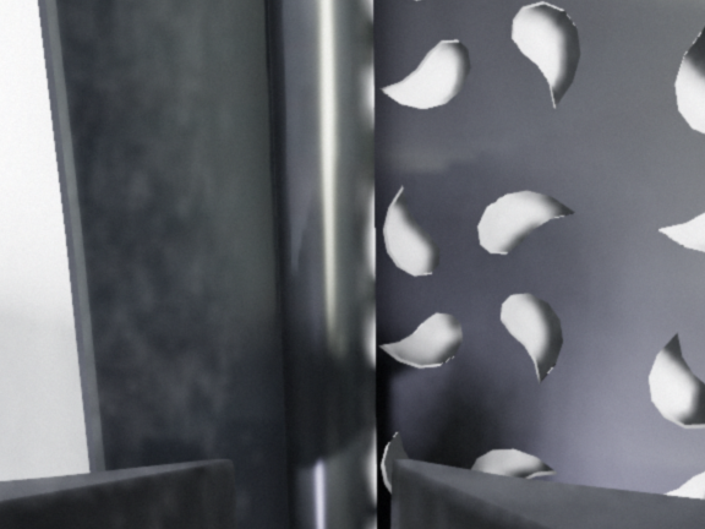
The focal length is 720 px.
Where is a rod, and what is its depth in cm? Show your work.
Pixel: (328, 367)
Opposite edges: (280, 334), (375, 333)
Size in pixels = √((375 − 280)² + (334 − 333)²) = 95 px
True size ≈ 1.2 cm
Depth = focal length × true size / size in pixels = 720 × 1.2 / 95 = 9.1 cm
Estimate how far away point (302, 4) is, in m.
0.081
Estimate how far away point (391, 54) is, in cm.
9.1
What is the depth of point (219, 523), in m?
0.074
